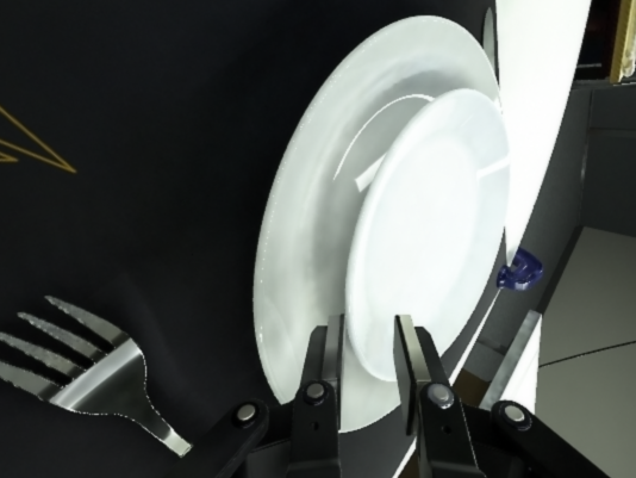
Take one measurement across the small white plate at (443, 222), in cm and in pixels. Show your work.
Physical size ≈ 18.0 cm
Edge pixels: (380, 378), (475, 90)
Size in pixels = √((475 − 380)² + (378 − 90)²) = 303 px
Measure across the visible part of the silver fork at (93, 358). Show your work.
Physical size ≈ 3.2 cm
Edge pixels: (67, 411), (111, 323)
Size in pixels = √((111 − 67)² + (411 − 323)²) = 98 px
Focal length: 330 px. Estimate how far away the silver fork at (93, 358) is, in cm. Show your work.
Depth = focal length × physical size ÷ size in pixels = 330 × 3.2 ÷ 98 = 10.8 cm
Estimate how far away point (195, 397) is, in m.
0.139
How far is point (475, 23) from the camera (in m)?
0.248
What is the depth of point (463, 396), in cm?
60.0
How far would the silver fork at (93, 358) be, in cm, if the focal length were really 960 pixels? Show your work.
Depth = focal length × physical size ÷ size in pixels = 960 × 3.2 ÷ 98 = 31.3 cm
